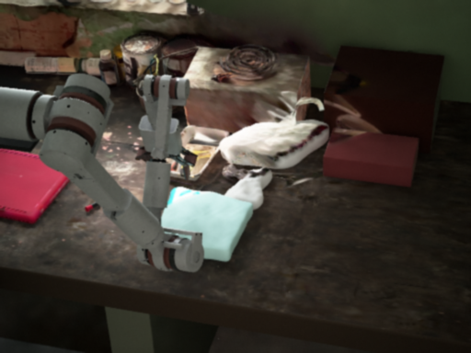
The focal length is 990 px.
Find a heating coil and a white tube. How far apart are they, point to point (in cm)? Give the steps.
Heating coil: pixel (249, 46), depth ≈ 270.3 cm
White tube: pixel (40, 62), depth ≈ 292.5 cm
Offset across the image ≈ 61.4 cm
Depth offset = 292.5 − 270.3 = 22.2 cm
Distance = √(offset across the image² + depth offset²) = √(61.4² + 22.2²) = 65.3 cm
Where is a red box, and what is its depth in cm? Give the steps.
Pixel: (370, 154)
Opposite edges: (325, 151), (415, 162)
Size in the image = √((415 − 325)² + (162 − 151)²) = 91 px
True size ≈ 22.2 cm
Depth = focal length × true size ÷ size in the image = 990 × 22.2 ÷ 91 = 241.5 cm
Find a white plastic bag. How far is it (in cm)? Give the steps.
Pixel: (285, 145)
Opposite edges: (236, 163), (318, 121)
Size in the image = √((318 − 236)² + (163 − 121)²) = 92 px
True size ≈ 24.7 cm
Depth = focal length × true size ÷ size in the image = 990 × 24.7 ÷ 92 = 265.8 cm
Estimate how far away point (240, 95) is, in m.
2.58
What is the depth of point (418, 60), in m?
2.62
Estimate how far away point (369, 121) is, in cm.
254.5
